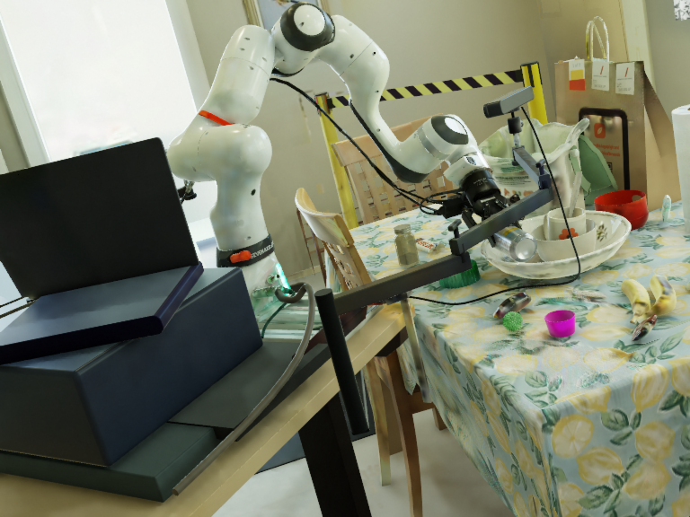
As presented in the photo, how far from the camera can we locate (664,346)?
1.40 metres

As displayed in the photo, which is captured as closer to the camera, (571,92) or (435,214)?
(435,214)

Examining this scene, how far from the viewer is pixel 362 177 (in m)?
2.94

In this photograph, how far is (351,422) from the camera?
137.0 centimetres

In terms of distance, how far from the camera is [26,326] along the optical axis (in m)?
1.36

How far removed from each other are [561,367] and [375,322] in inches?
16.07

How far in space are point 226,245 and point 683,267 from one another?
3.082 feet

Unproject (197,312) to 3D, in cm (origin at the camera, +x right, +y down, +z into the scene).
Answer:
(-25.3, 9.3, 141.2)

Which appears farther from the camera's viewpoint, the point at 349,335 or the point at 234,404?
the point at 349,335

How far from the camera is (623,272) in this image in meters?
1.74

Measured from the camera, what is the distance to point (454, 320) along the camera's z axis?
170.6 centimetres

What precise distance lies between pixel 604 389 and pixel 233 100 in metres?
0.91

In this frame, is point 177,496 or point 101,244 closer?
point 177,496

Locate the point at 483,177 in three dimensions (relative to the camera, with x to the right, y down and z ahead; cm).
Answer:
(31.7, -18.6, 188.4)

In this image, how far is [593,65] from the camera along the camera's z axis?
2125 millimetres

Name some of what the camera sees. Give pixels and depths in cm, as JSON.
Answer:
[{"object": "drink can", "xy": [520, 252], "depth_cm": 178.1}, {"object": "spice jar", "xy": [402, 240], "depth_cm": 205.7}, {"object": "wooden chair", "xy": [393, 372], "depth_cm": 210.3}, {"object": "bananas", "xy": [643, 311], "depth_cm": 150.5}, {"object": "magenta cup", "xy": [556, 323], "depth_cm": 150.3}, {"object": "laptop", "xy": [96, 249], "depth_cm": 147.7}]

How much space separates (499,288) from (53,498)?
1.00 metres

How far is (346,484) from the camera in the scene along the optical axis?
1951 mm
